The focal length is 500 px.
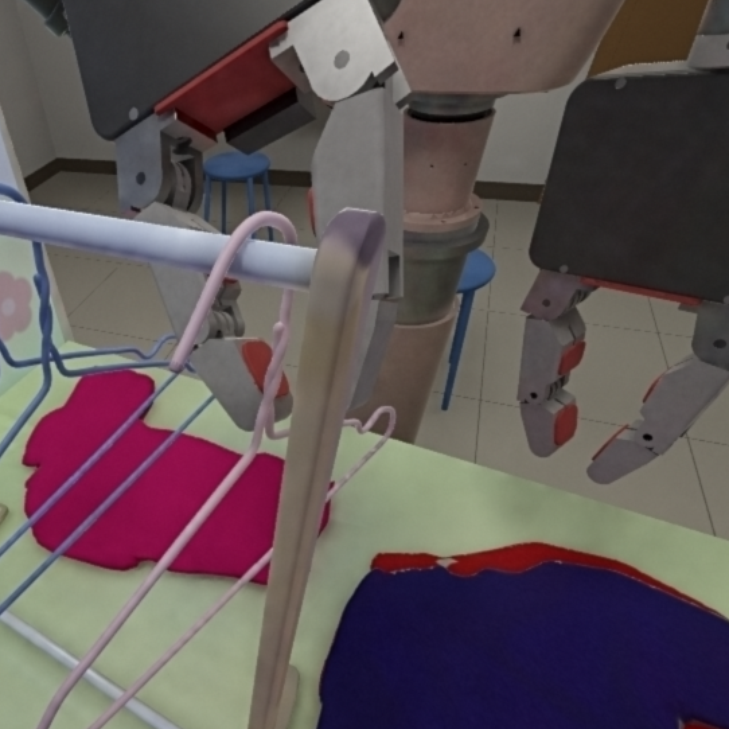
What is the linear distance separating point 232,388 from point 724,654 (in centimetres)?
55.2

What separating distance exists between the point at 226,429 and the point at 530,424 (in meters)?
0.400

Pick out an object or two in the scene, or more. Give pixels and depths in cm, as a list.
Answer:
- wooden drying rack [323, 347]: 14.8 cm

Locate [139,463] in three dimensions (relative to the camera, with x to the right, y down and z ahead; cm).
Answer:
(-31.4, 14.0, 59.9)

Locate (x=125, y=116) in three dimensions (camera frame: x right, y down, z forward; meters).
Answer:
(-0.122, -0.113, 0.240)

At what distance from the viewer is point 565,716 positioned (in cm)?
46.5

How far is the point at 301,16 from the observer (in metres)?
0.223

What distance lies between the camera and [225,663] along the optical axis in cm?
44.2

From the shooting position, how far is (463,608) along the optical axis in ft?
1.725

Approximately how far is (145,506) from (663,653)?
53.5cm

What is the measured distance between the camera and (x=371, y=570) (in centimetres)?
54.3

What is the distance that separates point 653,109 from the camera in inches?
15.02

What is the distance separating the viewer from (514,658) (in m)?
0.497

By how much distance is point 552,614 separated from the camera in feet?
1.782
